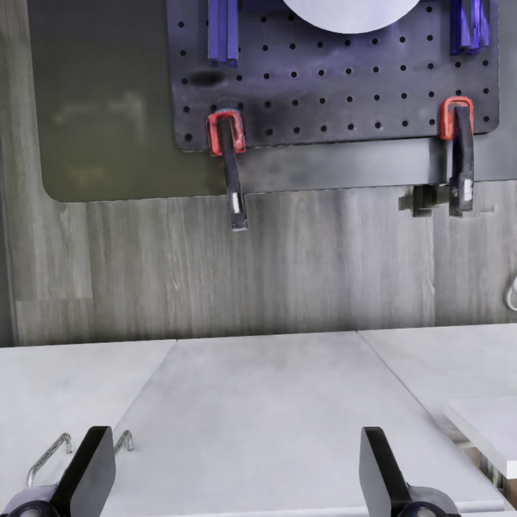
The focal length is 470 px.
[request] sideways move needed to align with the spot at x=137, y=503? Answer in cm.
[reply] 11.6 centimetres left
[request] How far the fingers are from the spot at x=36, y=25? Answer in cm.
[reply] about 43.9 centimetres
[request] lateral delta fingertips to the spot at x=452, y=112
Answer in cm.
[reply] 18.6 centimetres right
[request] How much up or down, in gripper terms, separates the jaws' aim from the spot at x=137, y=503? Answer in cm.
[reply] 25.7 centimetres down
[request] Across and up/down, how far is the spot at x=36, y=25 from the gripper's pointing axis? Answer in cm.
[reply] 20.2 centimetres left; 21.0 centimetres up
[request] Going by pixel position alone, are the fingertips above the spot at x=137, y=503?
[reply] yes
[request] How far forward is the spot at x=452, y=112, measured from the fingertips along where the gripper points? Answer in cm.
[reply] about 29.6 centimetres
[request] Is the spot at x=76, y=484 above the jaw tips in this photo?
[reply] no
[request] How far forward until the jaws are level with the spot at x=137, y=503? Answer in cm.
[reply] about 25.4 centimetres
